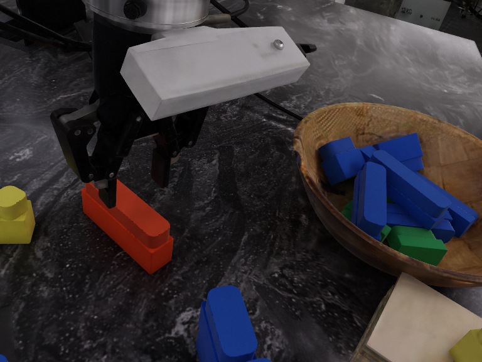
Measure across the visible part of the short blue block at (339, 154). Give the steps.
Actual span ≈ 6.1 cm
Opposite edges: (333, 140), (350, 178)
Span in pixels = √((350 - 333)² + (178 - 140)²) = 42 px
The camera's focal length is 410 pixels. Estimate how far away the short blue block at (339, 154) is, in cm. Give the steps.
Depth = focal length × actual span / span in pixels = 410 × 6.1 / 42 = 59.5 cm
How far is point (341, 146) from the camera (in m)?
0.614
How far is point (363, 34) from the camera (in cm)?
122.2
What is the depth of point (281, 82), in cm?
28.9
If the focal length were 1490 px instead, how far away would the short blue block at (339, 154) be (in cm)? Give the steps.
Depth = focal length × actual span / span in pixels = 1490 × 6.1 / 42 = 216.4 cm
